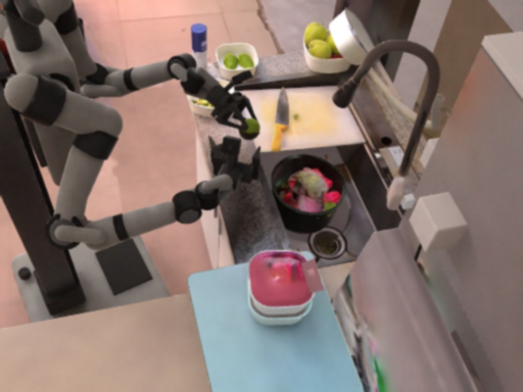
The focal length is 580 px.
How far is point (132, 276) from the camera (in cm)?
212.0
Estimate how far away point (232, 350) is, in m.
1.202
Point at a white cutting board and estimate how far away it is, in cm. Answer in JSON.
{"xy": [315, 121], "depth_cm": 185.0}
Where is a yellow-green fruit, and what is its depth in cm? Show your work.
Location: (318, 48)
Edges: (307, 49), (330, 49)
Apparent size = 330 − 307 = 23 px
Physical size ≈ 7.6 cm
Distance from the camera = focal length × physical size / apparent size = 580 × 7.6 / 23 = 191.7 cm
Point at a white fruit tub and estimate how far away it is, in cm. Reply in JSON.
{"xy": [330, 63], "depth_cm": 191.1}
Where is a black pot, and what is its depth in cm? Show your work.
Location: (297, 162)
Edges: (296, 154), (323, 228)
Apparent size = √((323 − 296)² + (228 − 154)²) = 79 px
Physical size ≈ 24.7 cm
Distance from the camera = focal length × physical size / apparent size = 580 × 24.7 / 79 = 181.3 cm
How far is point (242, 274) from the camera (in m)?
1.314
